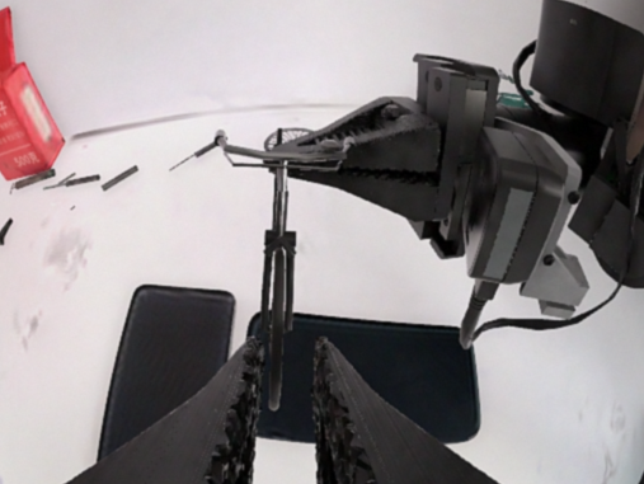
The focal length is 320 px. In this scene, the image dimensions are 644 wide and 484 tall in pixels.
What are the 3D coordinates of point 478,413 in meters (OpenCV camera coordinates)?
(0.102, 0.106, 0.169)

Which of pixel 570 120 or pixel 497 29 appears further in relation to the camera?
pixel 497 29

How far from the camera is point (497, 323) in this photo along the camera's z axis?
0.198 meters

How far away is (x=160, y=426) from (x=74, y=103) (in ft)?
1.345

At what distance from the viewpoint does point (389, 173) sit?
0.144 m

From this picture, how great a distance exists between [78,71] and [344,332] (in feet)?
1.238

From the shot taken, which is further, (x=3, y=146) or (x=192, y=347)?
(x=3, y=146)

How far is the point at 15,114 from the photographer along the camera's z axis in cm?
20.9

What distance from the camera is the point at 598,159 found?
0.149 m

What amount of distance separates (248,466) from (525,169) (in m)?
0.102

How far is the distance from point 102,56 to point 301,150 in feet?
0.948

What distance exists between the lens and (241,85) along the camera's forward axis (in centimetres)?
34.1

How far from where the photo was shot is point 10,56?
0.594 feet

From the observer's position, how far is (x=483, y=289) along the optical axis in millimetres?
112

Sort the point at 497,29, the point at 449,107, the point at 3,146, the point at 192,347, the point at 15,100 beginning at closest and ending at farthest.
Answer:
the point at 449,107 < the point at 192,347 < the point at 15,100 < the point at 3,146 < the point at 497,29

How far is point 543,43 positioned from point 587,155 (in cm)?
7.0

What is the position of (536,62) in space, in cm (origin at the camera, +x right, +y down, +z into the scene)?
(12.8, -10.4, 14.1)

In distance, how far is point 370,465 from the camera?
0.123ft

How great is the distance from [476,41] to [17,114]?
54.5cm

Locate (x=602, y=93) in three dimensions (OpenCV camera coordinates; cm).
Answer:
(15.2, -8.0, 11.5)

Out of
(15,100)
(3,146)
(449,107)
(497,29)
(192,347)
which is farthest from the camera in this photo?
(497,29)

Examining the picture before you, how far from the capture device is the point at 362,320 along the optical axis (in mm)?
202
